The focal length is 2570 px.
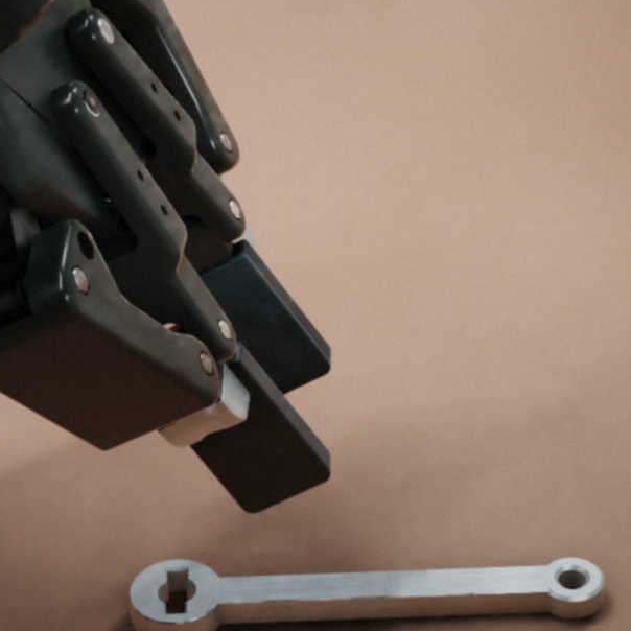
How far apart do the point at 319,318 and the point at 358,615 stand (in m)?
0.119

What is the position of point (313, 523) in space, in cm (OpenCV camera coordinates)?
(0.0, 5.1, 63.2)

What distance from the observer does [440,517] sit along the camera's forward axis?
0.632 meters

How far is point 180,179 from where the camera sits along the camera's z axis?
1.778ft

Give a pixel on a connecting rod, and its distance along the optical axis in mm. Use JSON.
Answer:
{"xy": [262, 599], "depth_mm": 600}

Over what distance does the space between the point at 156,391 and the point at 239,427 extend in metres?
0.049

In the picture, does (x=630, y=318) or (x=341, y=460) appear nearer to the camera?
(x=341, y=460)

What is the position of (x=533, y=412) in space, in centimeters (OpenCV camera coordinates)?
(5.6, 2.5, 66.4)

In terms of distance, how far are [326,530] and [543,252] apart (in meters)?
0.129

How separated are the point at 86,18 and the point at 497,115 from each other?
10.96 inches

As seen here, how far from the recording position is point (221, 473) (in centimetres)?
54.8

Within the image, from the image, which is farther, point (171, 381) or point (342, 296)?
point (342, 296)

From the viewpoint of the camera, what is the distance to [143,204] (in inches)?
19.87

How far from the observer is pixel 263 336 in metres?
0.570

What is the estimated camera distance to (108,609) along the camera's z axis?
24.05 inches

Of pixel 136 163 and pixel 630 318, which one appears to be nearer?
pixel 136 163

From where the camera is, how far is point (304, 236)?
73.0cm

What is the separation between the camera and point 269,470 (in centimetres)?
54.7
